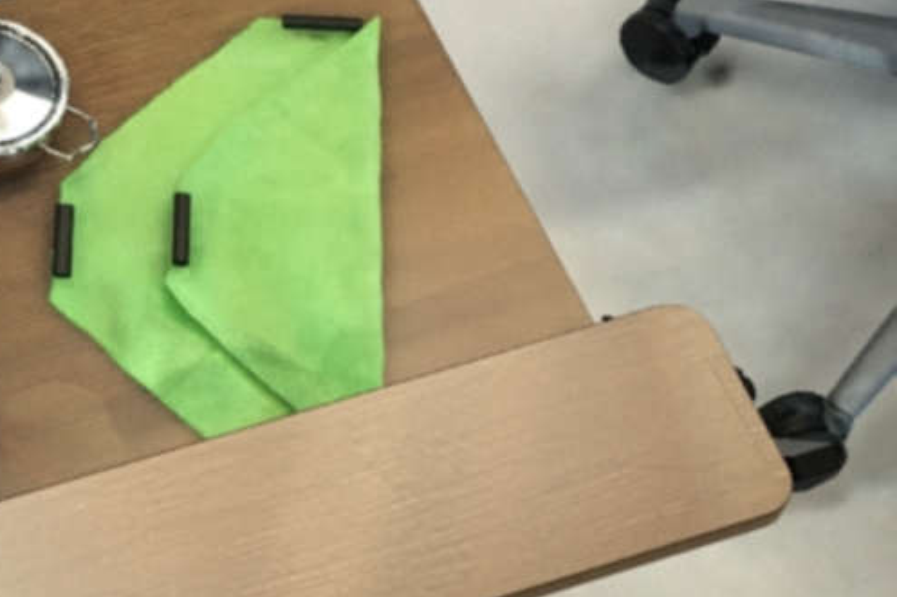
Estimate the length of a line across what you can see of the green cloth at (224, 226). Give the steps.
Actual span ≈ 19.3 cm
Opposite edges: (54, 229), (380, 225)
Apparent span = √((380 − 54)² + (229 − 225)²) = 326 px
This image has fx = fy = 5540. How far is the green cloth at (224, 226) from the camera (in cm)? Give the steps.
Distance = focal length × actual span ÷ apparent span = 5540 × 19.3 ÷ 326 = 328.0 cm
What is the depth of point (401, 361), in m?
3.220
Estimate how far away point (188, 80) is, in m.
3.313
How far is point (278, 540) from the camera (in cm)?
299.1
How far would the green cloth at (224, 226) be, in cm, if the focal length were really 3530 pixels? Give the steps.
Distance = focal length × actual span ÷ apparent span = 3530 × 19.3 ÷ 326 = 209.0 cm
